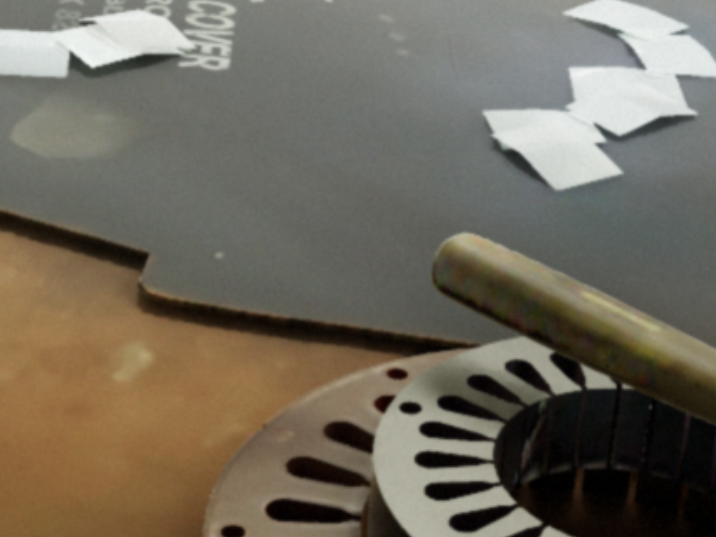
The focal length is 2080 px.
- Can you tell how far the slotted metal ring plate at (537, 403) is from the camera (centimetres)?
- Approximately 35.7 cm.
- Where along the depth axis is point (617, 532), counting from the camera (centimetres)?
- Approximately 38.3 cm.
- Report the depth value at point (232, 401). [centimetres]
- Approximately 41.3 cm.
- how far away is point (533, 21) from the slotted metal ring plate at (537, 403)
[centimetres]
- Approximately 24.9 cm.
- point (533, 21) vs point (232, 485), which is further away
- Point (533, 21).
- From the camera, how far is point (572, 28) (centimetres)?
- Approximately 58.6 cm.
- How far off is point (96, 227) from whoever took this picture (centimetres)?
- Approximately 46.4 cm.
